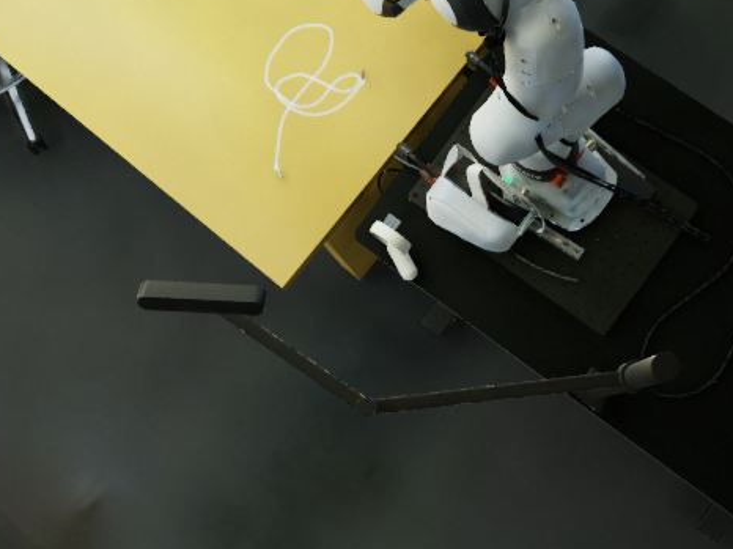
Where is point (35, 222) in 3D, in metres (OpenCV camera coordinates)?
(-1.003, -0.157, 3.210)

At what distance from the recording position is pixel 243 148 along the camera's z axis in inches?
84.20

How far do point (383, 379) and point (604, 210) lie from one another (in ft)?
3.791

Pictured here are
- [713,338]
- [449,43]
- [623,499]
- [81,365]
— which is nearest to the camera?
[713,338]

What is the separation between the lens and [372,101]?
6.965 feet

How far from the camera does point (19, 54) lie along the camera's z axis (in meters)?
2.221

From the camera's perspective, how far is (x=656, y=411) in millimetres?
1977

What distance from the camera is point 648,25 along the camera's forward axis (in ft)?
10.136

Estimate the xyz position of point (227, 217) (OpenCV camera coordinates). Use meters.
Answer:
(-0.278, -0.113, 2.122)

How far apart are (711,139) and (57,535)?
2.120 m

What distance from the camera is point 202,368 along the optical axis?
10.135 feet

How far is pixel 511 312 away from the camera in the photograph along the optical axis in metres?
2.032

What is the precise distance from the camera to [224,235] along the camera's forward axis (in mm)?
2118

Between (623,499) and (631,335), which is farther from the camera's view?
(623,499)

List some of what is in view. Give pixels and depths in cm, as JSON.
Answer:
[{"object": "hand controller", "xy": [392, 243], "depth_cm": 199.4}, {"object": "white cord", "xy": [290, 107], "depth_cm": 212.6}]

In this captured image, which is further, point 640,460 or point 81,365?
point 81,365

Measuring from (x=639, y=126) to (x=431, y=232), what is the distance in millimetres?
441

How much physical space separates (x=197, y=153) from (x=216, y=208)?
0.121 m
